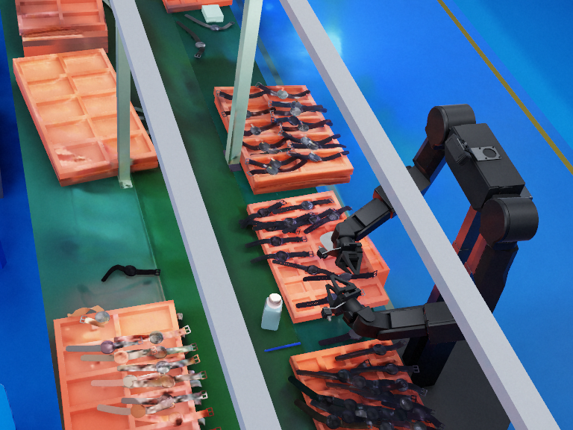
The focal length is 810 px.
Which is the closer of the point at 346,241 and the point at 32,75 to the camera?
the point at 346,241

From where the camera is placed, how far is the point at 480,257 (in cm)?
228.3

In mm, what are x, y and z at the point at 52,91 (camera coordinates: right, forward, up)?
(-917, 3144, 484)

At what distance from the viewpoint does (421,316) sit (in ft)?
8.007

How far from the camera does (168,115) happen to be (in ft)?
6.351

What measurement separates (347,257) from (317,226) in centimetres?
33.9

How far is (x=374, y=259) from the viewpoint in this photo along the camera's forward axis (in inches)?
142.92

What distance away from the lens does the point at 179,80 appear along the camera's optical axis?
3437mm

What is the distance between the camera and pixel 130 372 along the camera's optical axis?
236.3 cm

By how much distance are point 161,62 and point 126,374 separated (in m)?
1.629

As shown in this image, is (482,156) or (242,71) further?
(242,71)

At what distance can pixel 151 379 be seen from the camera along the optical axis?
2.335 m

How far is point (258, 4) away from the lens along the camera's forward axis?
8.603ft

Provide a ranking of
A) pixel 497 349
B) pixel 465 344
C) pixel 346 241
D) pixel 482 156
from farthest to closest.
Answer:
pixel 465 344 > pixel 346 241 > pixel 482 156 > pixel 497 349

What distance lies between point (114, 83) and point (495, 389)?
7.114ft

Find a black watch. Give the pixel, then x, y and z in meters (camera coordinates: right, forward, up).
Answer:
[390, 371], at (0.324, 2.529, -0.486)

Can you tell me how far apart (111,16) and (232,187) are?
3.932 ft

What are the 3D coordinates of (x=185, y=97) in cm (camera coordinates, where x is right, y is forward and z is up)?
(-42.2, 336.7, 49.1)
